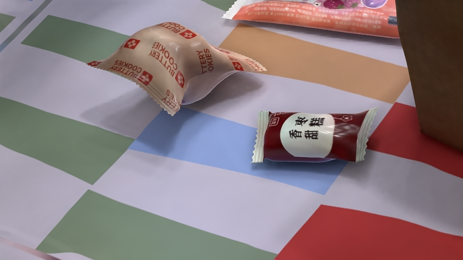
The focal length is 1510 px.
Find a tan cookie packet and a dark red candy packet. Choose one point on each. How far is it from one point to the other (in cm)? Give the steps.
Tan cookie packet: at (187, 80), depth ~ 74.9 cm
Dark red candy packet: at (323, 136), depth ~ 71.2 cm
Offset across the image ~ 7.1 cm
Depth offset = 74.9 - 71.2 = 3.7 cm
Total distance = sqrt(offset across the image**2 + depth offset**2) = sqrt(7.1**2 + 3.7**2) = 8.0 cm
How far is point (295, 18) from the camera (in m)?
0.80
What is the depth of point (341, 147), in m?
0.71
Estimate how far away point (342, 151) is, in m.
0.71
